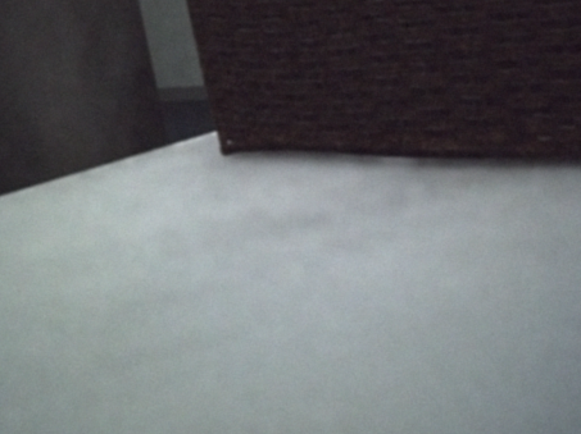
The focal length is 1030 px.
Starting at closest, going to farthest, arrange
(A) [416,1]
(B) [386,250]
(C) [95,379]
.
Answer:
1. (C) [95,379]
2. (B) [386,250]
3. (A) [416,1]

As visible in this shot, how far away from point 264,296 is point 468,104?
0.570 feet

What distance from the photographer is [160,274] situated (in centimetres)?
40.9

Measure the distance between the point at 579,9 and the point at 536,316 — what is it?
0.581 ft

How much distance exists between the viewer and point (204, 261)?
415mm

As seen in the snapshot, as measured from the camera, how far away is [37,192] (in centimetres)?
63.6

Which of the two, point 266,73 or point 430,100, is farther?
point 266,73

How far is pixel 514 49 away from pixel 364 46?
91 millimetres

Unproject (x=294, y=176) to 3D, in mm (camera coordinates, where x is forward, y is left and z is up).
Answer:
(543, -2, 22)

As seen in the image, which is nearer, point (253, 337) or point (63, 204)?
point (253, 337)

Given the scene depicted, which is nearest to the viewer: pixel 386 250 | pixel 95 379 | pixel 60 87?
pixel 95 379

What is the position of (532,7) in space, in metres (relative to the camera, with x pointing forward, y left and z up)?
(0.438, -0.104, 0.090)

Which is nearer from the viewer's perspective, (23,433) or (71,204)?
(23,433)

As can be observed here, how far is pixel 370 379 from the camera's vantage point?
0.902ft

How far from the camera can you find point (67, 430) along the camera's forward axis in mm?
279

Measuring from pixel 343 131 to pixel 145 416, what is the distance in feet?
0.981

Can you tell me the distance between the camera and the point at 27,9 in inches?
28.14

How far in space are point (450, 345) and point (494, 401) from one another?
0.039 metres

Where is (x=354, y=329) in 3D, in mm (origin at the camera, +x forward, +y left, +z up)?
(312, -19, -34)

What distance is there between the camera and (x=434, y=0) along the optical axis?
18.67 inches

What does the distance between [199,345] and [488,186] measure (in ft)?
0.581

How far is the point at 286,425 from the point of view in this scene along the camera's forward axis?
0.844 ft

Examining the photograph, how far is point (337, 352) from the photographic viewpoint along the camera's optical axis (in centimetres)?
29.7
